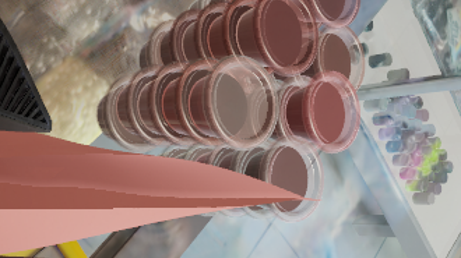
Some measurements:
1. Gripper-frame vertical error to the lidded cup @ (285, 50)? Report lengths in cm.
The gripper's vertical error to the lidded cup @ (285, 50), expressed in its own frame, is 8.1 centimeters up.
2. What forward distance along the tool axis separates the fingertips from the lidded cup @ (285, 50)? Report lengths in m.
Still 0.189 meters.
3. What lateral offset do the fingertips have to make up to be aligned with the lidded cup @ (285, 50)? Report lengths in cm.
For the lidded cup @ (285, 50): 6.1 centimeters to the right.
